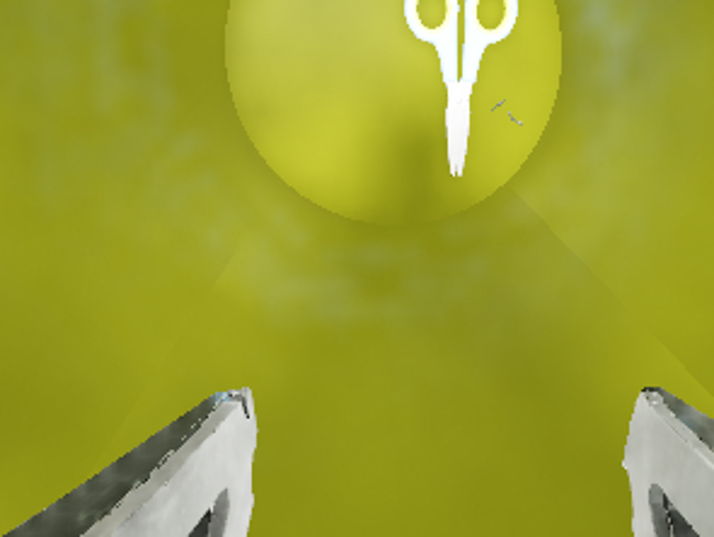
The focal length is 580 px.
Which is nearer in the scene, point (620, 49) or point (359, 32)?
point (620, 49)

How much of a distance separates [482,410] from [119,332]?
0.13m

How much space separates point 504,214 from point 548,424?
0.17m

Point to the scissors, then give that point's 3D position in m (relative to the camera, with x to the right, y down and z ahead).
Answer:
[446,54], at (0.058, -0.132, 0.345)

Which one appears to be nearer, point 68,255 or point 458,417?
point 68,255

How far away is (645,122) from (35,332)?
0.852 ft

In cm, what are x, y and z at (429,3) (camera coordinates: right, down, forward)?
(4.7, -16.2, 34.2)

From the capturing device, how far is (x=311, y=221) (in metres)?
0.36

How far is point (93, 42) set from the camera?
0.726ft

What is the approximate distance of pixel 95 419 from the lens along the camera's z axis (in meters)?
0.17

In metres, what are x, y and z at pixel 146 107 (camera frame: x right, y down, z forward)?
(-0.087, -0.070, 0.262)

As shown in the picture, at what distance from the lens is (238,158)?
34.7 cm

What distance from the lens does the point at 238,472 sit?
87 millimetres

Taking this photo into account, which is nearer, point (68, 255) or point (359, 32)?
point (68, 255)

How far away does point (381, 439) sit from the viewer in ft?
0.72

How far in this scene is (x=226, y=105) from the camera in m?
0.35

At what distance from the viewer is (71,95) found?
0.21 meters

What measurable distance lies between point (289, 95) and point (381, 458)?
240 mm
